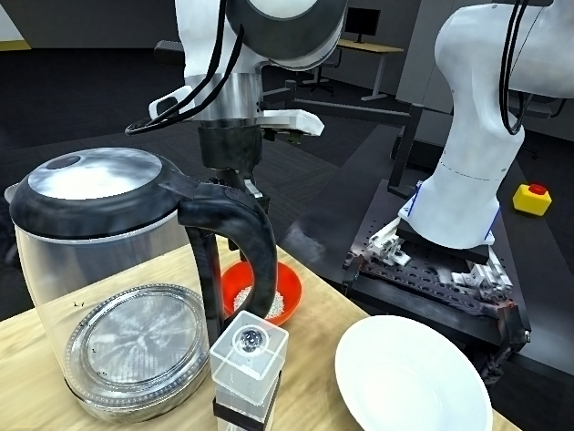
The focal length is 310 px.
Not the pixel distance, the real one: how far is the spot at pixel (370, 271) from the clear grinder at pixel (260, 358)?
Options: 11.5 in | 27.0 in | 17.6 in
17.6 in

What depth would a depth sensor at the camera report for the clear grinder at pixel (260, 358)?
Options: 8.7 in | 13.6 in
8.7 in

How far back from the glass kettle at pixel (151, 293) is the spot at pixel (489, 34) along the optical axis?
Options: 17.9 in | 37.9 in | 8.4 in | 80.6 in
8.4 in

